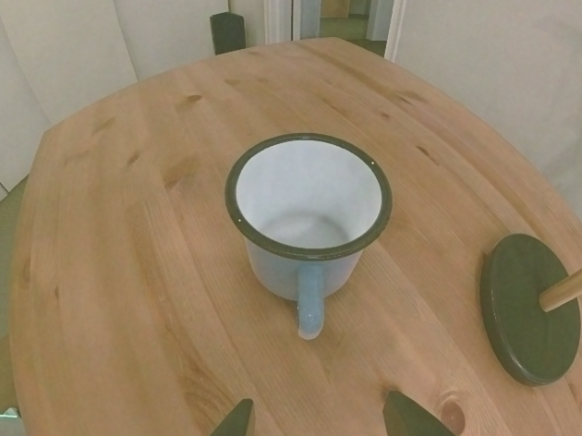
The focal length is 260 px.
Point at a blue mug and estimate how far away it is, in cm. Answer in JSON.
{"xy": [333, 213], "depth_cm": 21.0}
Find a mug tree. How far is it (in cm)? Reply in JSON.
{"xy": [549, 330], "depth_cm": 13.9}
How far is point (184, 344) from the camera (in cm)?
16.5
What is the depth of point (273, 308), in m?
0.180
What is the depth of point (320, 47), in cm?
48.2
